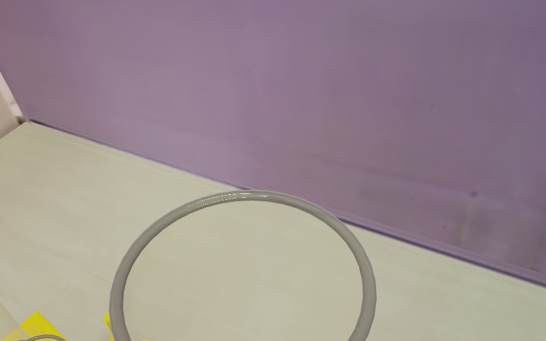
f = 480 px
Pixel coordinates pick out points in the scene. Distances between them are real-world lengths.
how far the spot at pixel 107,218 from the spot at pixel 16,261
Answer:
3.4 inches
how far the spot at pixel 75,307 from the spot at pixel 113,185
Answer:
5.7 inches
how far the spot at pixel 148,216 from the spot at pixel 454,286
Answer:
10.9 inches
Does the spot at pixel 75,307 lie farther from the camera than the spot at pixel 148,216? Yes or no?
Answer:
No
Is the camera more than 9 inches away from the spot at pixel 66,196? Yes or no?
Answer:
Yes
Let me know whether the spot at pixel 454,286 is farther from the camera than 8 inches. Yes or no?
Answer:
Yes
